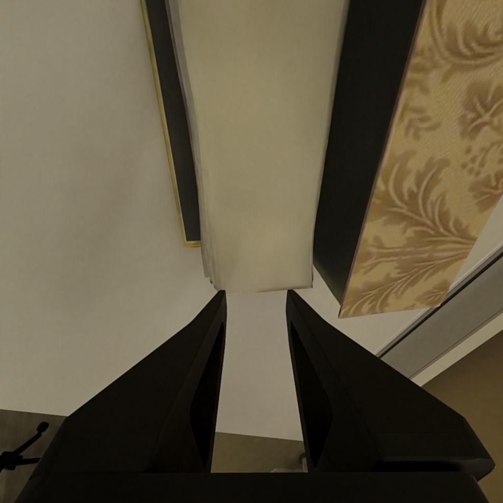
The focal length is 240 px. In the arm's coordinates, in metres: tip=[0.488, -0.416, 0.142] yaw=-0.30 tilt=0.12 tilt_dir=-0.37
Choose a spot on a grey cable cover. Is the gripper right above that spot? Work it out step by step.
Grey cable cover: pixel (473, 302)
Where the gripper would land: (243, 233)
Offset right in the picture ≈ 0.361 m
Offset up in the picture ≈ -0.186 m
Picture right, in the arm's axes = (cos(yaw), sin(yaw)) = (cos(-0.30), sin(-0.30)) = (0.955, -0.296)
Picture up, in the arm's axes = (-sin(yaw), cos(yaw)) = (0.296, 0.955)
Move = offset right × picture right + offset up × picture up = 0.361 × (0.955, -0.296) + (-0.186) × (0.296, 0.955) = (0.290, -0.284) m
New position = tip + move = (0.488, -0.416) + (0.290, -0.284) = (0.778, -0.700) m
Length of the move = √(0.290² + (-0.284)²) = 0.406 m
Lined up (within 0.02 m)? 0.406 ≥ 0.02, so no
